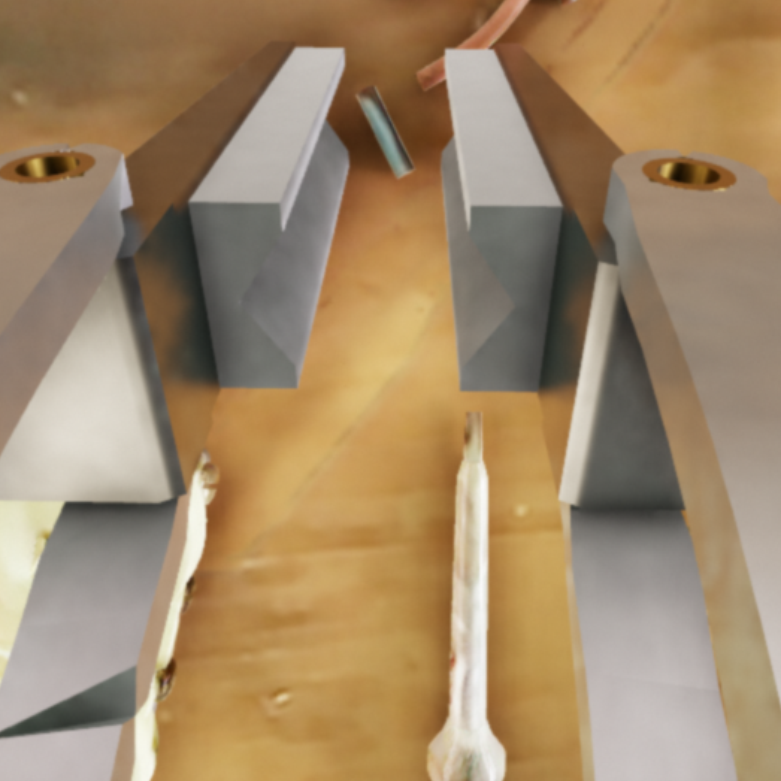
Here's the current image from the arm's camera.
<question>So is the short orange-pink cylinder at (x=486, y=41) left of the fingers, or right of them?
(a) left
(b) right</question>
<answer>b</answer>
<question>What's the along-axis gap between the gripper tips and the short orange-pink cylinder at (x=486, y=41), in cm? Roughly is fine.</question>
<answer>1 centimeter</answer>
<question>Give me the fingertip distance to the surface at (x=420, y=90). I need it in cm. Roughly is fine.</question>
<answer>1 centimeter</answer>
<question>aim check on the surface at (x=384, y=29), tolerance 2.1 centimeters
(a) No
(b) Yes</question>
<answer>b</answer>
